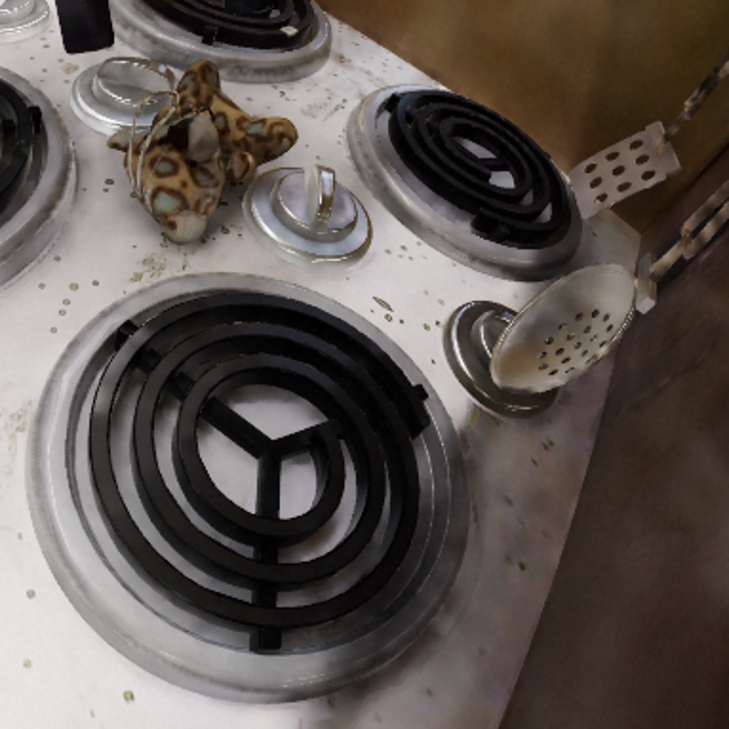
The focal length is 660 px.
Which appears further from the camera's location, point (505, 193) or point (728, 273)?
point (505, 193)

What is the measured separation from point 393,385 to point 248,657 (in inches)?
3.77

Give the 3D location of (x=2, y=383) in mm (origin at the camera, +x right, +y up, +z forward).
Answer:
(-103, -5, 167)

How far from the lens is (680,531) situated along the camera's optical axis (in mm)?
161

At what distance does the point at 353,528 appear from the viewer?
0.17 m

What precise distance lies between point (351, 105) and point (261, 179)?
97 millimetres

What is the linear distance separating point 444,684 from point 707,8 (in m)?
0.34

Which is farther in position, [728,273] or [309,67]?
[309,67]

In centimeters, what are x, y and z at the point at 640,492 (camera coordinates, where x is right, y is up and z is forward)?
(8.9, -4.1, 19.5)

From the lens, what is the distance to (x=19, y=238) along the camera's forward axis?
0.18 meters

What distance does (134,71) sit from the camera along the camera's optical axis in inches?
9.35

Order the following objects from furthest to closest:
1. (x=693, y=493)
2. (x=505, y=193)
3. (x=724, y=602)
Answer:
1. (x=505, y=193)
2. (x=693, y=493)
3. (x=724, y=602)

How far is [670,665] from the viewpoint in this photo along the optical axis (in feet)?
0.42

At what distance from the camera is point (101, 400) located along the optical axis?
160 mm

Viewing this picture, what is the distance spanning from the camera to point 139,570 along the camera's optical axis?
145mm

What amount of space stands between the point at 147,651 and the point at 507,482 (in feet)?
0.45

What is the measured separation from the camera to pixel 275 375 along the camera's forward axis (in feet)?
0.63
